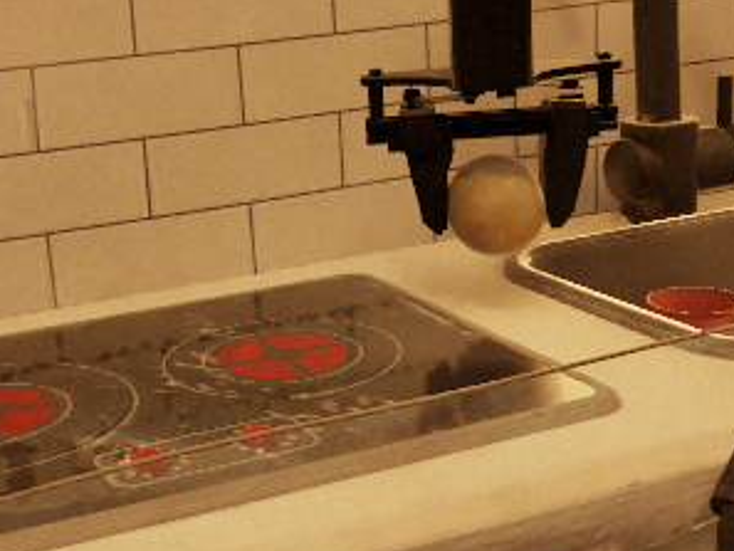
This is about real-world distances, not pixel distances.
| the spot at (6, 67) to the spot at (25, 112) dist | 2.1 centimeters |
| depth margin the spot at (643, 181) over the spot at (532, 352) | 17.3 centimeters |
| the spot at (589, 112) depth value | 50.8 centimeters |
| more distant of the beige rounded toy food at (480, 213) / the spot at (413, 8) | the spot at (413, 8) |
| camera depth of the spot at (221, 23) | 57.2 centimeters |
| camera range to the spot at (25, 112) | 54.0 centimeters |
| the spot at (6, 67) camera range | 53.1 centimeters |
